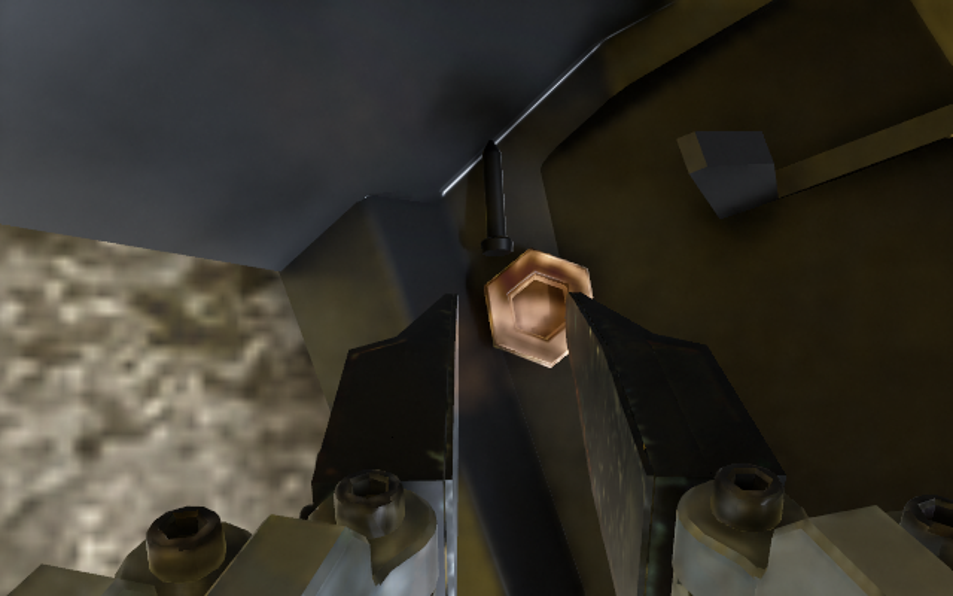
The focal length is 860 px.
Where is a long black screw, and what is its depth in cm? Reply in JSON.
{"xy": [492, 188], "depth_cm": 19.6}
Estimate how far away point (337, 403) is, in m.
0.085
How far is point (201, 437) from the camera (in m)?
0.200
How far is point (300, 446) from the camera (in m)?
0.204
